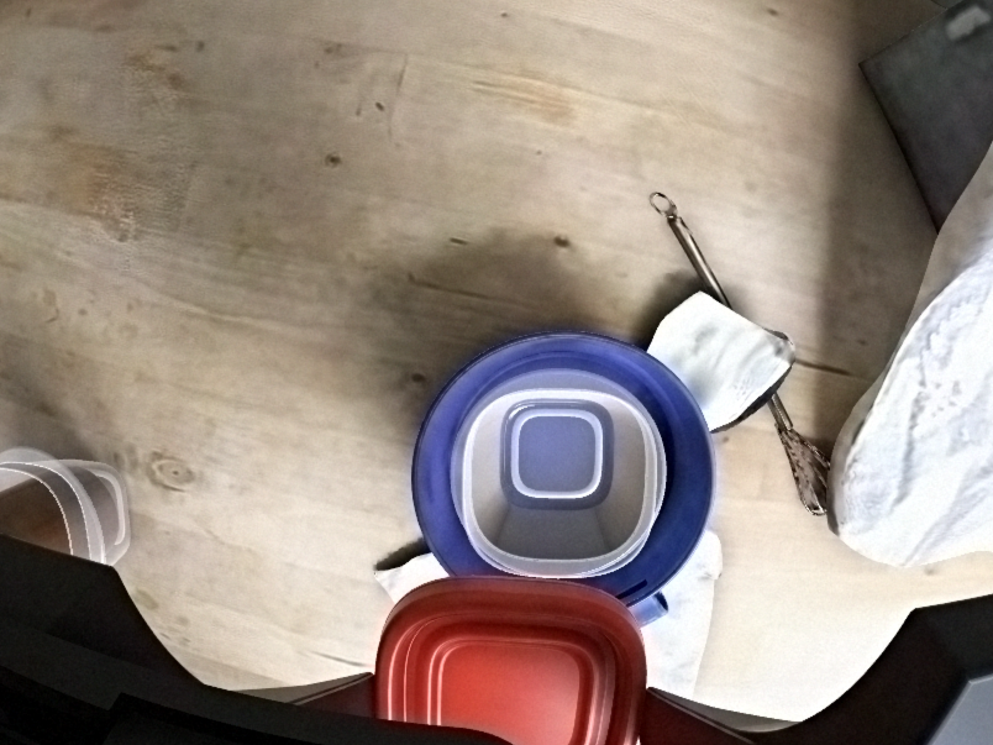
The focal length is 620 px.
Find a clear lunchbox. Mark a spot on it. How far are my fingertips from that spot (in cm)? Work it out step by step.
Where the fingertips would meet: pixel (504, 697), depth ≈ 13.8 cm
Clear lunchbox: pixel (518, 463), depth ≈ 25.6 cm
Forward = object depth − fingertip depth = 25.6 − 13.8 = 11.8 cm
Right of the fingertips ≈ 0.4 cm
Down from the fingertips ≈ -3.6 cm
Distance = √(forward² + right² + down²) = √(11.8² + 0.4² + (-3.6)²) = 12.3 cm
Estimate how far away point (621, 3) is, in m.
0.273
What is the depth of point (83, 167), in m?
0.251
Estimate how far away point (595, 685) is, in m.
0.133
